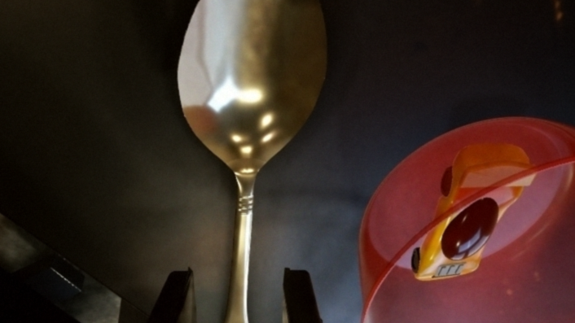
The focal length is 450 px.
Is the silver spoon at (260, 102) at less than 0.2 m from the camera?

yes

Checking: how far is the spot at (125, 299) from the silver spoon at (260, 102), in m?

~0.114 m

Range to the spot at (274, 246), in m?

~0.192 m

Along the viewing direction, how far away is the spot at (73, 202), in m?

~0.159 m

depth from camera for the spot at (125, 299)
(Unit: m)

~0.195 m

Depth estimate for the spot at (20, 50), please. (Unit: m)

~0.124 m

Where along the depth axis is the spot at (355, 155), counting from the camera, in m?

~0.170 m

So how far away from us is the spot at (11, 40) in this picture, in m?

~0.122 m

